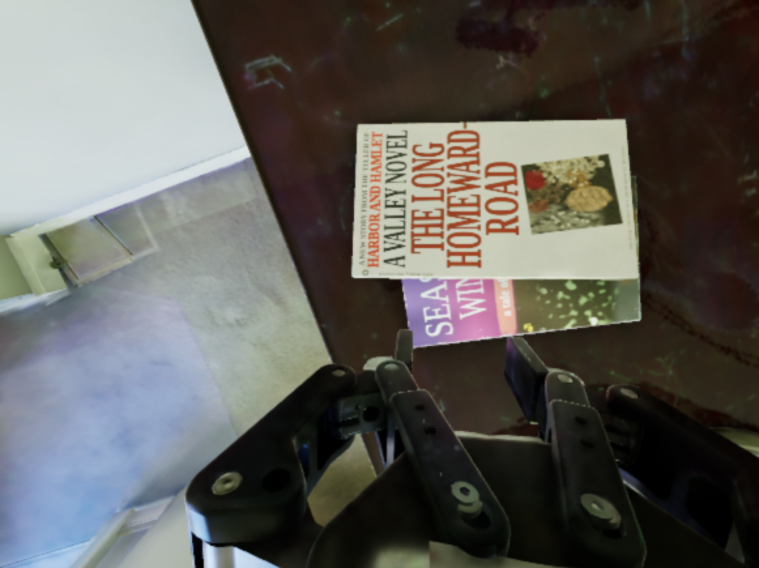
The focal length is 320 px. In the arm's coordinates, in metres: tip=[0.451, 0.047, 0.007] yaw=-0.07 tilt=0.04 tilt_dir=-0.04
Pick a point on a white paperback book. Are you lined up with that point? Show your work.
White paperback book: pixel (576, 212)
Spot straight below the gripper: (440, 307)
Offset right in the image ≈ 0.080 m
Offset up in the image ≈ 0.075 m
Image right, in the arm's axes = (cos(yaw), sin(yaw)) = (cos(-0.07), sin(-0.07)) = (0.998, -0.070)
Image up, in the arm's axes = (-sin(yaw), cos(yaw)) = (0.070, 0.998)
Move = offset right × image right + offset up × image up = 0.080 × (0.998, -0.070) + 0.075 × (0.070, 0.998) = (0.085, 0.069) m
Goal = tip + move = (0.451, 0.047) + (0.085, 0.069) = (0.536, 0.116) m
Distance to move = √(0.085² + 0.069²) = 0.109 m
Lined up (within 0.02 m)? 0.109 ≥ 0.02, so no
